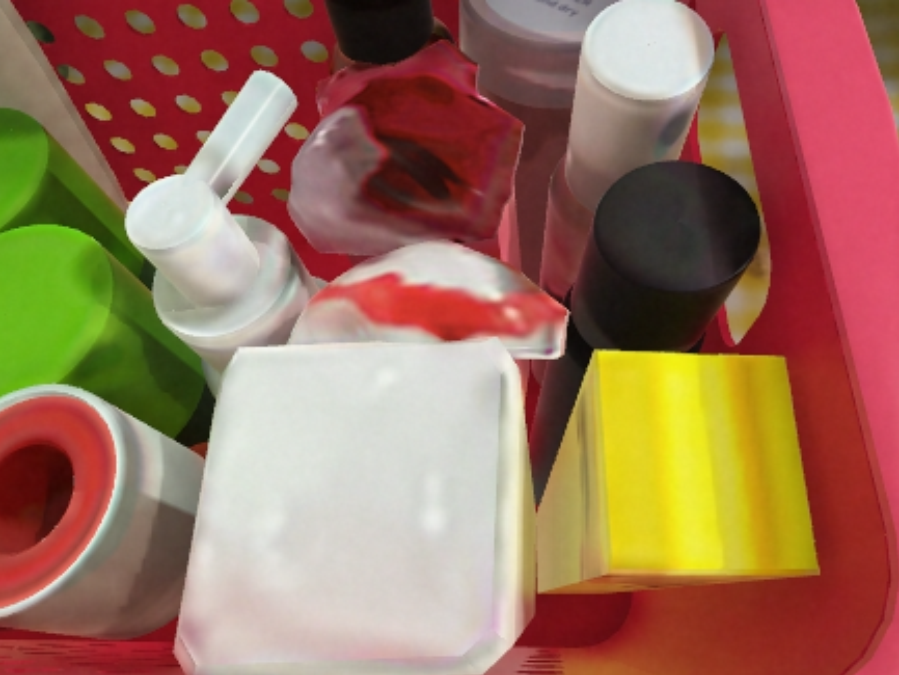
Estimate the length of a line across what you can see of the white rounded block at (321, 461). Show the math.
Physical size: about 5.3 cm
Edge pixels: (207, 448), (533, 487)
Apparent size = sqrt((533 - 207)^2 + (487 - 448)^2) = 328 px
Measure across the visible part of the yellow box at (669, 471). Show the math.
Physical size: about 3.8 cm
Edge pixels: (659, 353), (679, 587)
Apparent size = sqrt((679 - 659)^2 + (587 - 353)^2) = 235 px
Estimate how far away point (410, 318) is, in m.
0.096
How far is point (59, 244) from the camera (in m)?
0.127
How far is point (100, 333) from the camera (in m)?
0.118
